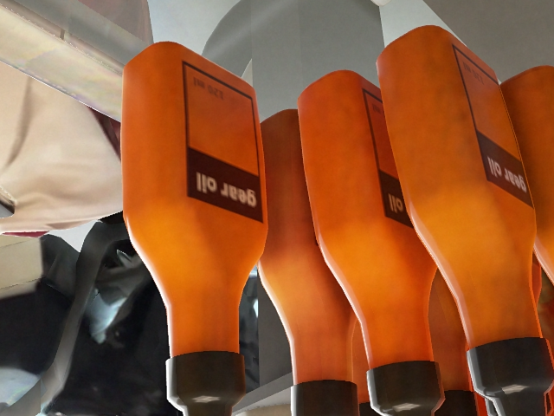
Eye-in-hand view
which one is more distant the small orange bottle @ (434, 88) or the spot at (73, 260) The spot at (73, 260).
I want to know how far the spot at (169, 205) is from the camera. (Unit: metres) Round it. 0.22 meters.
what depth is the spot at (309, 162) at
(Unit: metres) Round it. 0.26 meters.
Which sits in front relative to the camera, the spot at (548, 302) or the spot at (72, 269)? The spot at (548, 302).
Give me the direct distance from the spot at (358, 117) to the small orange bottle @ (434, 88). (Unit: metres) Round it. 0.03 meters.
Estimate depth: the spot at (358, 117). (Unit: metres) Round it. 0.26 meters.
